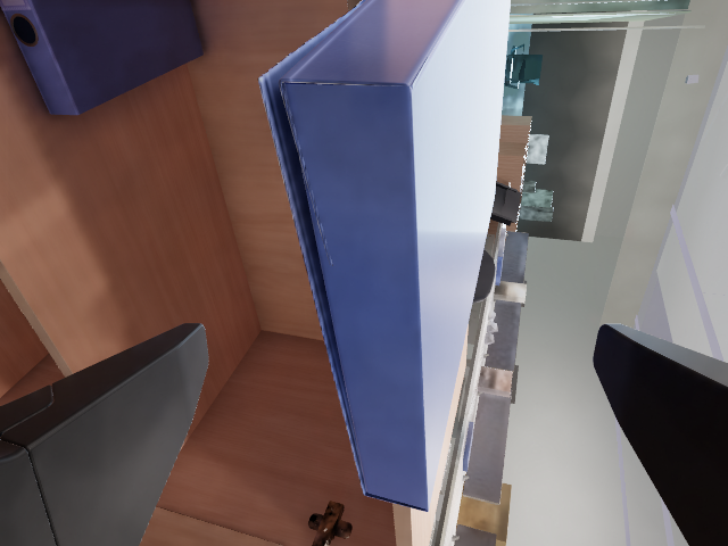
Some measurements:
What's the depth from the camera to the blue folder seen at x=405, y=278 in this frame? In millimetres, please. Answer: 161 mm.
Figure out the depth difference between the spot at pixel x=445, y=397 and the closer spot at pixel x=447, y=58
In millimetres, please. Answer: 121 mm.
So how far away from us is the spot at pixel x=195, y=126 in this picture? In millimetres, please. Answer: 738 mm.
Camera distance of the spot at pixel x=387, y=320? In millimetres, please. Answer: 178 mm.
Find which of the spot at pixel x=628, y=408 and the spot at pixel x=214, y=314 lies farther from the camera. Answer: The spot at pixel x=214, y=314.
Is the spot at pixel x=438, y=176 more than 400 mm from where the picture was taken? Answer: No.
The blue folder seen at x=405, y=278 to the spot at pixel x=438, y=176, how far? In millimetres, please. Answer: 38 mm.
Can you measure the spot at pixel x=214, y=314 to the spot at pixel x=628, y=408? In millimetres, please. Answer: 811 mm.
